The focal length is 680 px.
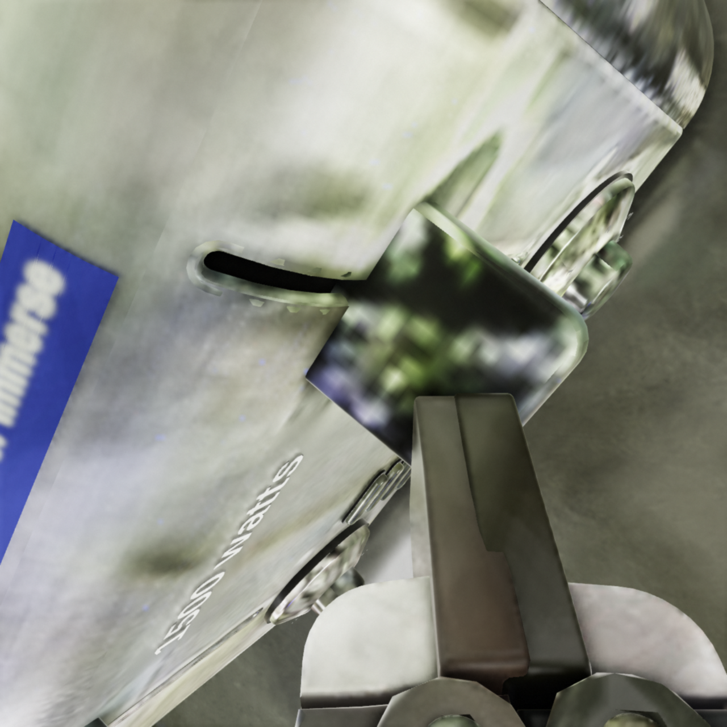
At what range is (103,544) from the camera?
0.11 m

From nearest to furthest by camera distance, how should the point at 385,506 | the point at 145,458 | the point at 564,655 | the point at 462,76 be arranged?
the point at 564,655 < the point at 462,76 < the point at 145,458 < the point at 385,506

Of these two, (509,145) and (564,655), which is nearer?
(564,655)

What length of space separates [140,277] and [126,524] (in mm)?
45

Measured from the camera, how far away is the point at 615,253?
0.550ft

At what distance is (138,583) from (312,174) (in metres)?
0.08

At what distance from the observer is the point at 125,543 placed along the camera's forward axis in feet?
0.35

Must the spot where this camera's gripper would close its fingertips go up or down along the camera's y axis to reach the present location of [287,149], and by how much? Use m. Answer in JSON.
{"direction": "up", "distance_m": 0.035}

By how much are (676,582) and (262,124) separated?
8.51 inches

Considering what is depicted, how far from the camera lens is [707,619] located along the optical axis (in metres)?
0.22

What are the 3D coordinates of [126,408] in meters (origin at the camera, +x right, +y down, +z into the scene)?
(-0.031, 0.006, 0.090)

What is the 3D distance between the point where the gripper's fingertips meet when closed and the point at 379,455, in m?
0.10

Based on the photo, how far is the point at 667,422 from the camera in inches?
8.58

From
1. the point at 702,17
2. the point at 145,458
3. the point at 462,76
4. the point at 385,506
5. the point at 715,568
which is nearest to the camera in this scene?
the point at 462,76

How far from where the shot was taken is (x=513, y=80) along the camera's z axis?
84 millimetres

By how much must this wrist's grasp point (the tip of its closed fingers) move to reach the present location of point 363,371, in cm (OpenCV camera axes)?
(-1.2, -1.1, 0.8)

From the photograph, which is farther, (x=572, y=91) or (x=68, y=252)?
(x=572, y=91)

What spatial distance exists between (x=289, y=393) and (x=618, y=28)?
73mm

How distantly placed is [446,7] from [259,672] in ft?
1.11

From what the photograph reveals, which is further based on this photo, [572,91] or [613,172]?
[613,172]

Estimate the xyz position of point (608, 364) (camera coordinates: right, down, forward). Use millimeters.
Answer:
(81, 0, 224)

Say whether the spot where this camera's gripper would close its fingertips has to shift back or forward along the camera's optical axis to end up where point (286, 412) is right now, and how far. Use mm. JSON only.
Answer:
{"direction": "forward", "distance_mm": 18}

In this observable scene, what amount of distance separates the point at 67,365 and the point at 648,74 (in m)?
0.11

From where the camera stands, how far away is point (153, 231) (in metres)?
0.07

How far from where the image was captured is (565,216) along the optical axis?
0.15 meters

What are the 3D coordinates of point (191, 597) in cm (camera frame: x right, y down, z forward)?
(-3.5, 4.8, 13.9)

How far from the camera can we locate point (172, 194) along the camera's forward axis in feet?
0.24
